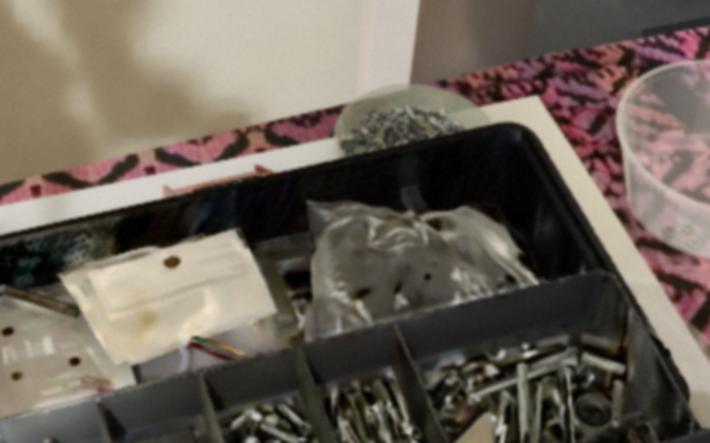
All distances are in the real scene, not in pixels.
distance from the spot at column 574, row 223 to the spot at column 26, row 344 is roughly 27 centimeters
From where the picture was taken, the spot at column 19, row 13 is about 138 centimeters away.
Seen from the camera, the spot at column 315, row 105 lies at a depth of 163 centimeters.
